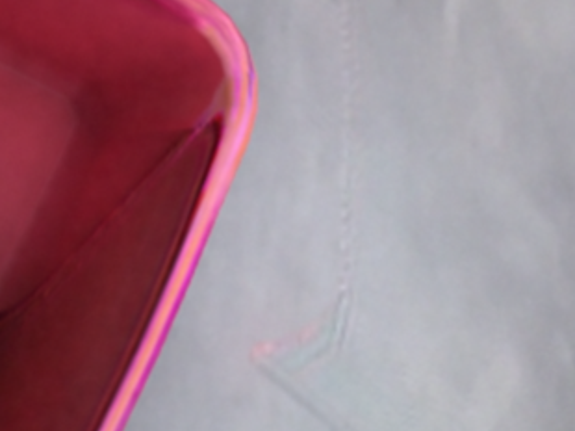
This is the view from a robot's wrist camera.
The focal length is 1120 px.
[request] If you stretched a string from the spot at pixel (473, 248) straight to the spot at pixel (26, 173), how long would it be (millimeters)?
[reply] 130 millimeters.
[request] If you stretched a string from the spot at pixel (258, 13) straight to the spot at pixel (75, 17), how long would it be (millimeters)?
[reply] 69 millimeters.
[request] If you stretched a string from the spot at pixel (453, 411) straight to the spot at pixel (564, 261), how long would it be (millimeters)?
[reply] 56 millimeters.
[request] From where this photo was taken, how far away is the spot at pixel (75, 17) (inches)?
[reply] 9.1 inches.
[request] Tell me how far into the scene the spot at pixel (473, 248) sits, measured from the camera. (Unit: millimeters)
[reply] 320 millimeters.
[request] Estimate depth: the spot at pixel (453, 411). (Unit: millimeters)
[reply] 319 millimeters.
